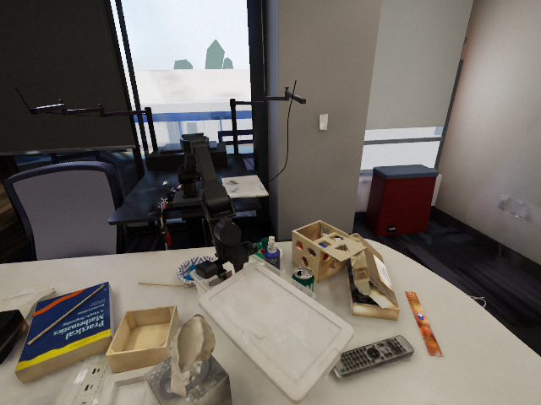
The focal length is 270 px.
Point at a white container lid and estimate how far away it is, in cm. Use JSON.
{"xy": [297, 357], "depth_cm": 52.7}
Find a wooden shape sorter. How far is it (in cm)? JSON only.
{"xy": [305, 239], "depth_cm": 88.3}
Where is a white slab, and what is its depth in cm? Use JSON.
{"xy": [249, 188], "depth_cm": 128.7}
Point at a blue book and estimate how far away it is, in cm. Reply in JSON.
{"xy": [86, 322], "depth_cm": 70.1}
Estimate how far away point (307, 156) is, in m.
2.101
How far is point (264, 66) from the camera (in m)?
2.186
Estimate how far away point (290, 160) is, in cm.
209.3
